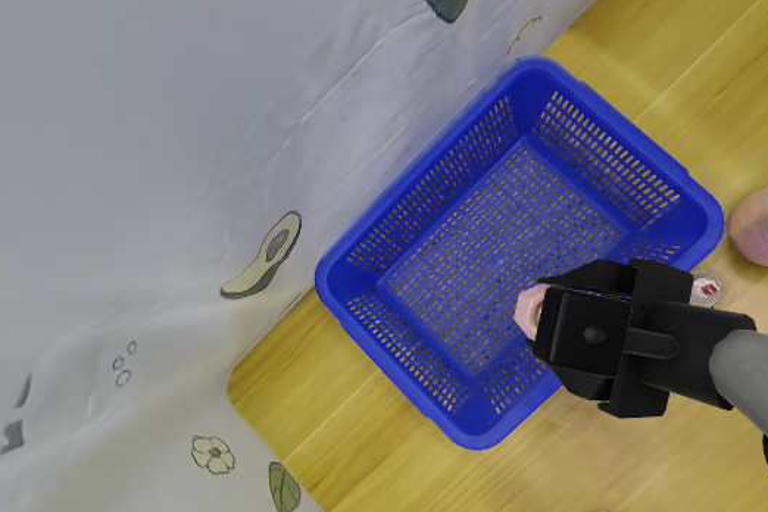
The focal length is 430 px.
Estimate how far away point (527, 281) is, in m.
0.51
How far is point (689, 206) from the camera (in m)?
0.41
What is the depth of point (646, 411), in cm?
28.9
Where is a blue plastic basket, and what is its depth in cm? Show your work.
Location: (474, 417)
Edge pixels: (389, 378), (639, 128)
Size in the image = √((639 − 389)² + (378 − 128)²) = 354 px
True size ≈ 34.2 cm
Distance from the camera = focal length × true size ÷ size in the image = 430 × 34.2 ÷ 354 = 41.5 cm
